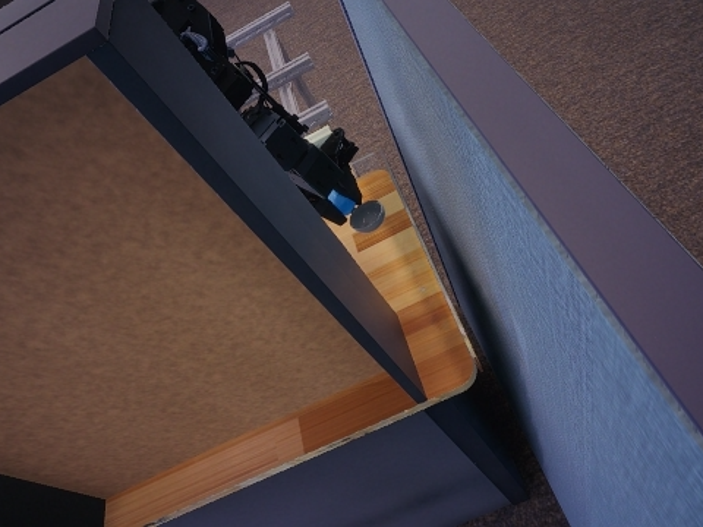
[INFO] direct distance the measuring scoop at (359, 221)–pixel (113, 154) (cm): 27.5
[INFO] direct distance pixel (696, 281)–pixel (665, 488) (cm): 8.1
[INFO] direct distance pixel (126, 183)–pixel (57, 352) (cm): 14.8
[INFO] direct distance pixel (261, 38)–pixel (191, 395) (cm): 197.1
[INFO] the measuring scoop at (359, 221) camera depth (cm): 49.4
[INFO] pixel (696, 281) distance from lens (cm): 15.5
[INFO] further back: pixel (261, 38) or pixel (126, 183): pixel (261, 38)
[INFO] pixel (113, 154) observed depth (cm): 24.6
